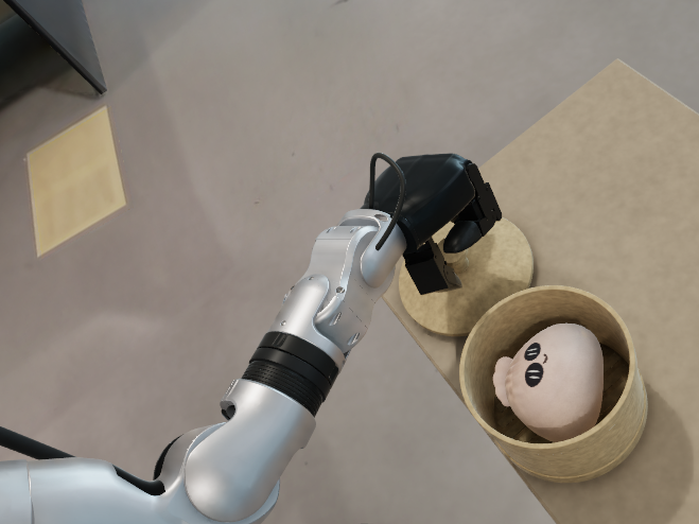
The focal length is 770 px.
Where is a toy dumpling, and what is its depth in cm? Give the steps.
Position in the image: (570, 393)
Edges: (515, 413), (602, 355)
Size in the image = sqrt((602 - 515)^2 + (413 - 355)^2) = 105 px
Physical size: about 8.1 cm
Depth = focal length * physical size / size in the image = 770 * 8.1 / 105 = 59.4 cm
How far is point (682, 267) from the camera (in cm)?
66.8
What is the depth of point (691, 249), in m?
0.673
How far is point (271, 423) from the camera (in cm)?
49.5
